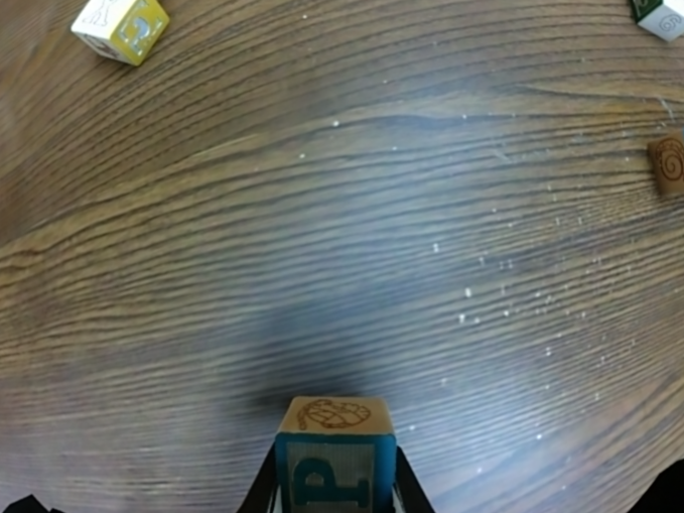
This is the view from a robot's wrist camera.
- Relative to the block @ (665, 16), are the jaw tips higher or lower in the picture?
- lower
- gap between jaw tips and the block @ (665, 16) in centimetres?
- 27.8 centimeters
